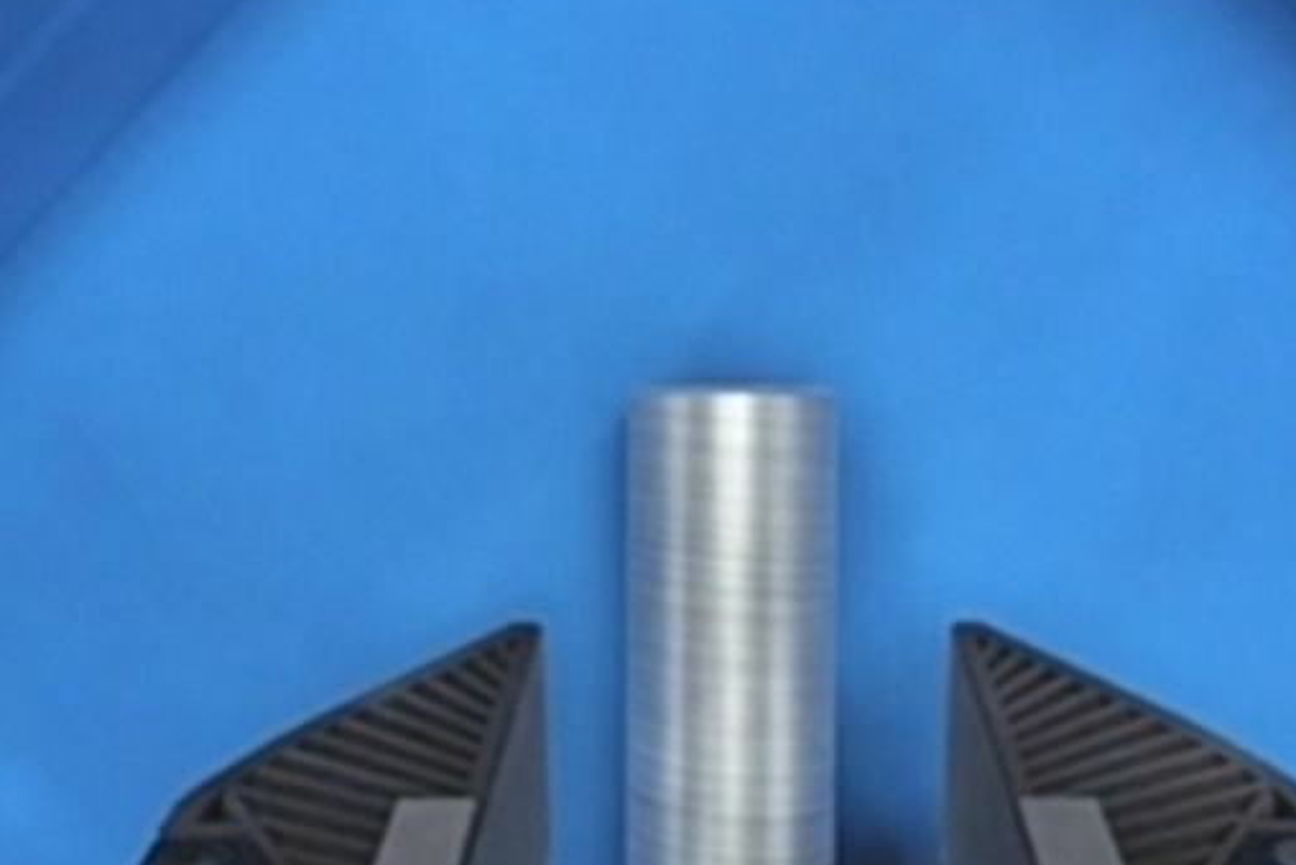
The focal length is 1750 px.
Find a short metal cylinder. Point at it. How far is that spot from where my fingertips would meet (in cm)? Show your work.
Where the fingertips would meet: at (746, 731), depth: about 18.2 cm
Short metal cylinder: at (756, 595), depth: about 19.1 cm
Forward = object depth - fingertip depth = 19.1 - 18.2 = 0.9 cm
Right of the fingertips: about 0.1 cm
Down from the fingertips: about -1.3 cm
Total distance = sqrt(forward^2 + right^2 + down^2) = sqrt(0.9^2 + 0.1^2 + (-1.3)^2) = 1.6 cm
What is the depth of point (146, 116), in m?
0.212
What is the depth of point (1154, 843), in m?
0.134
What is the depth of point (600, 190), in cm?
21.4
